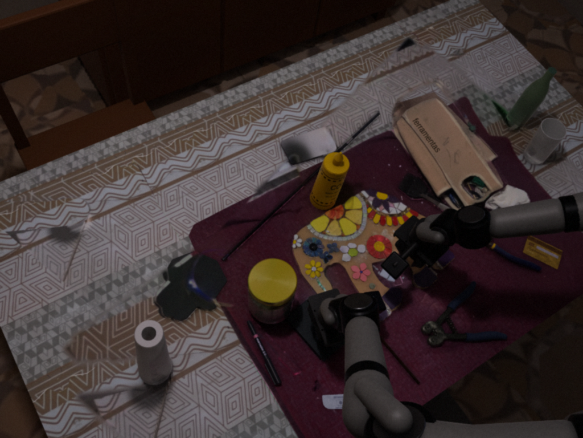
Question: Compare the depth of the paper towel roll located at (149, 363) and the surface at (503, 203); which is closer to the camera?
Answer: paper towel roll located at (149, 363)

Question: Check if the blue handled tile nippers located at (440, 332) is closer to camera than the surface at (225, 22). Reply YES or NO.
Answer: YES.

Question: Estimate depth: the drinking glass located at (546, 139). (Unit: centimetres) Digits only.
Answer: 142

